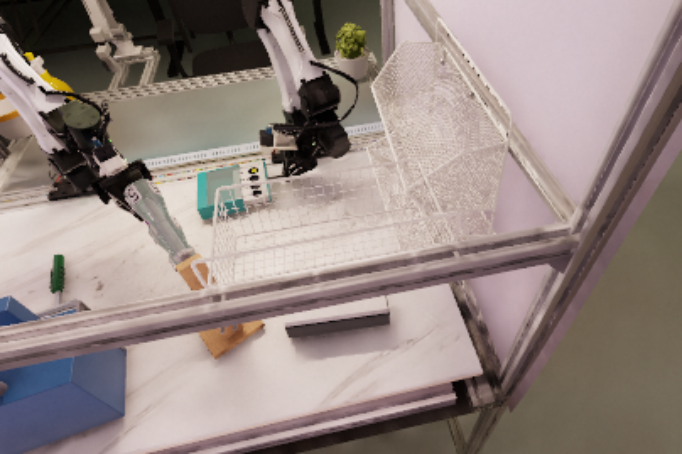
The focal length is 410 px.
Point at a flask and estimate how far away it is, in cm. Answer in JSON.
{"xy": [151, 203], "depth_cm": 63.2}
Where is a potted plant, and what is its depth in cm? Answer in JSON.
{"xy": [351, 46], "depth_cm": 133.2}
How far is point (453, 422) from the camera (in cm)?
126.4
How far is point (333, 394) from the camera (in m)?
0.720
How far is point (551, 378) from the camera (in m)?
1.482
